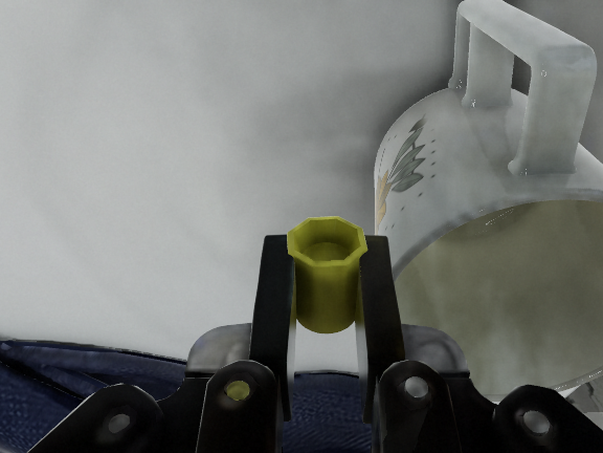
The actual distance between the spot at (588, 384) and the spot at (546, 392) is close to 130.7 cm.
The distance between the camera and the spot at (272, 80) comes out to 20.8 cm.
Measured from the camera, the spot at (513, 343) is 20.1 cm away.
The spot at (588, 384) appears at a camera distance of 118.6 cm.
